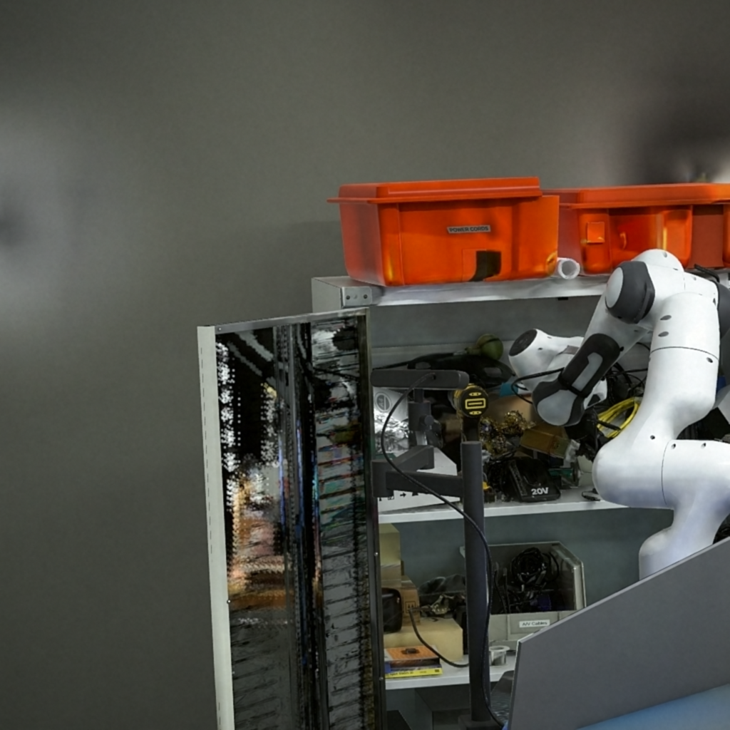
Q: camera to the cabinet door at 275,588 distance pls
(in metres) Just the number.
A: 3.63
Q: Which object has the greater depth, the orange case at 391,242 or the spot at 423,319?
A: spot at 423,319
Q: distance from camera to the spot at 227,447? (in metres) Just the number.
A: 3.52
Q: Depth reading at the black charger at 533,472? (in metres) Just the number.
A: 3.99
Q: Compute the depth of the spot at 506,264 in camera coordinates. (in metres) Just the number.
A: 3.74
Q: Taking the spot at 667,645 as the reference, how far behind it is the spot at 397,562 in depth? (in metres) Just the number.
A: 1.14
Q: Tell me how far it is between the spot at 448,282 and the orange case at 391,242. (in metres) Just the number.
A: 0.14
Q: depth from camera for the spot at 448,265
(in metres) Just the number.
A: 3.72
